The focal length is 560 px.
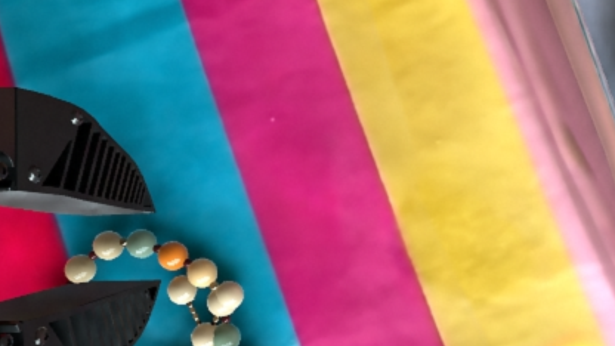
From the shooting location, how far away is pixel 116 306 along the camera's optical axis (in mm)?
155

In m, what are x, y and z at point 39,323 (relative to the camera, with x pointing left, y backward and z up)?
(0.058, -0.126, -0.033)

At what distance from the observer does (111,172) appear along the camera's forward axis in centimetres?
16.2

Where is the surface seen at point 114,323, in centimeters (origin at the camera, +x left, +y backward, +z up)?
(5.1, -15.4, -4.0)

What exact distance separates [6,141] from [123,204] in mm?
46

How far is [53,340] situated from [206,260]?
0.062 meters

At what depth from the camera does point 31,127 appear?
13.1cm

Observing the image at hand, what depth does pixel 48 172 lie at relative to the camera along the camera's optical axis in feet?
0.442

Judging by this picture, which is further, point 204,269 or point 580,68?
point 204,269

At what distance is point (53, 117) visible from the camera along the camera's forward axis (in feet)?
0.453

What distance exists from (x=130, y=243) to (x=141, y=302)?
0.092 feet

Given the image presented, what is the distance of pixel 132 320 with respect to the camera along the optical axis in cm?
16.4

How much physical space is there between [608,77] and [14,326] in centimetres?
17.4

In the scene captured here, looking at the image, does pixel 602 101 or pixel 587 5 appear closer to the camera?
pixel 602 101

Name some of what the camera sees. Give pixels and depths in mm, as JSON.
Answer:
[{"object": "multicolour bead bracelet", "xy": [228, 296], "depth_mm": 181}]

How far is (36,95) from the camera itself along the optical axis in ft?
0.435

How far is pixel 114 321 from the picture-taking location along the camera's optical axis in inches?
6.05

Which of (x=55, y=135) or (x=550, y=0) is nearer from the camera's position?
(x=55, y=135)
